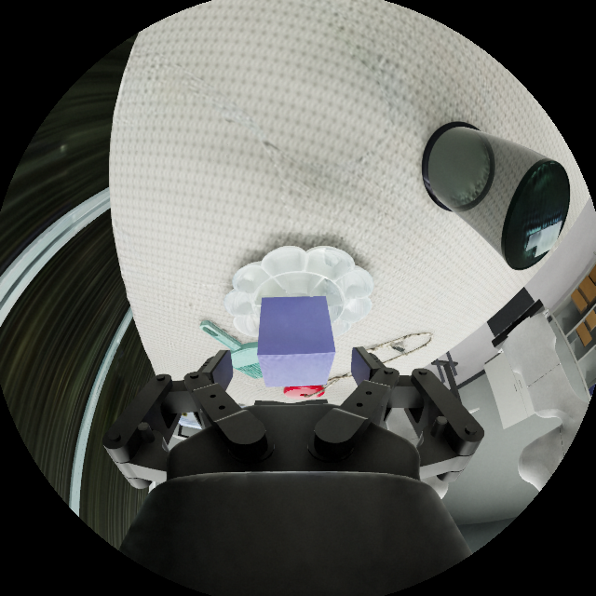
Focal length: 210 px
Q: Tell me how far into the scene the purple cube block seen at column 283, row 327 sits, measured from the camera.
(A) 13 cm
(B) 20 cm
A: (B) 20 cm
Q: is the black pen holder seen at column 521, row 223 closer than 15 cm to the camera
(A) No
(B) Yes
A: (B) Yes
Q: the depth at the spot at column 304, row 387?
(A) 21 cm
(B) 44 cm
A: (B) 44 cm
Q: Checking: how far is the spot at column 272, row 355 from the black pen holder seen at column 521, row 223?
(A) 20 cm
(B) 5 cm
(C) 10 cm
A: (A) 20 cm
Q: In three-dimensional space, how far apart are the spot at column 336, row 512 and the purple cube block seen at column 283, row 327?
(A) 9 cm
(B) 18 cm
A: (B) 18 cm
Q: Quick one: the spot at column 283, row 304 or the spot at column 336, row 512, which is farther out from the camera?
(A) the spot at column 283, row 304
(B) the spot at column 336, row 512
A: (A) the spot at column 283, row 304
Q: Taking the spot at column 237, row 411 as the closer one, how much farther is the spot at column 495, row 323?
(A) 30 cm
(B) 17 cm
(C) 10 cm
(D) 6 cm
A: (A) 30 cm
Q: I'm checking: the spot at column 272, row 355 further than 10 cm from the camera?
(A) Yes
(B) No
A: (A) Yes
